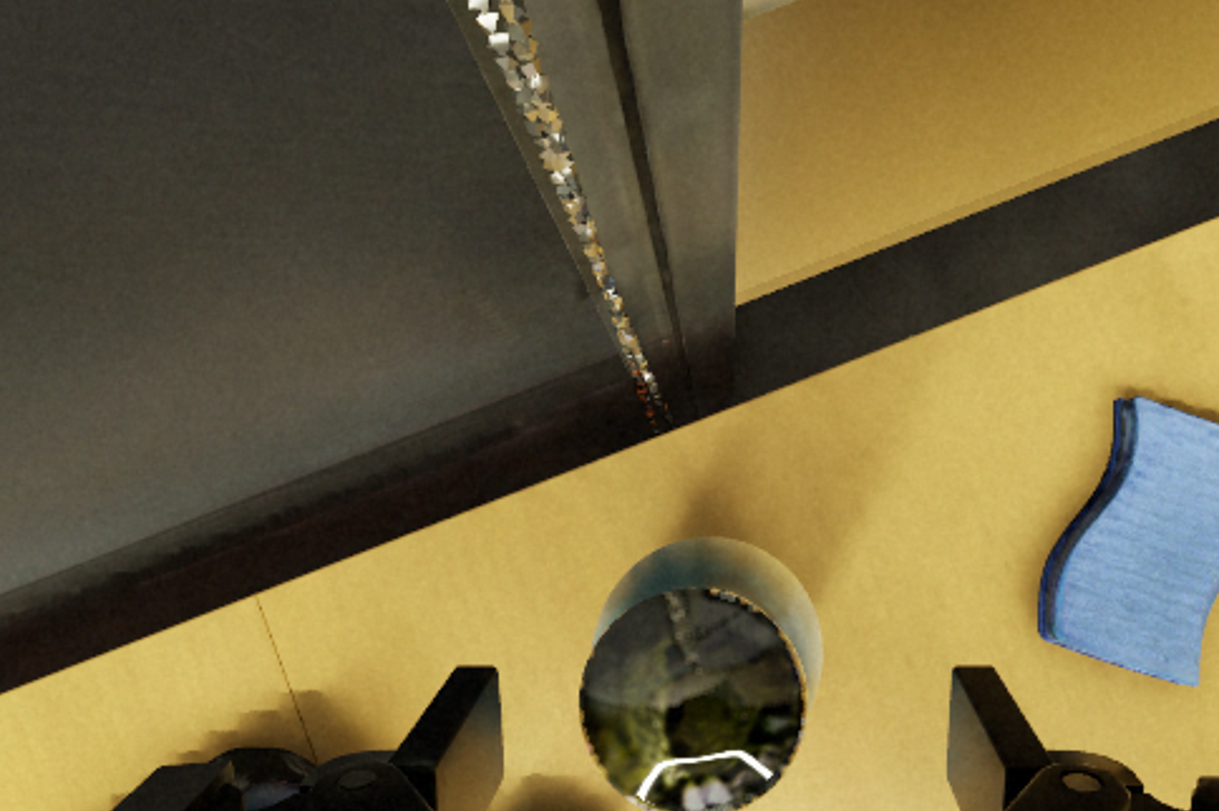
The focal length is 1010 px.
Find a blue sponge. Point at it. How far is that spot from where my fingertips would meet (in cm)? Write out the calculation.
Where the fingertips would meet: pixel (723, 698), depth ≈ 18.5 cm
Blue sponge: pixel (1179, 547), depth ≈ 41.4 cm
Forward = object depth − fingertip depth = 41.4 − 18.5 = 22.9 cm
Right of the fingertips ≈ 18.4 cm
Down from the fingertips ≈ -1.9 cm
Straight-line distance = √(forward² + right² + down²) = √(22.9² + 18.4² + (-1.9)²) = 29.4 cm
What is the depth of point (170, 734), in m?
0.43
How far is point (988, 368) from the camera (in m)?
0.44
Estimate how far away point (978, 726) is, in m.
0.15
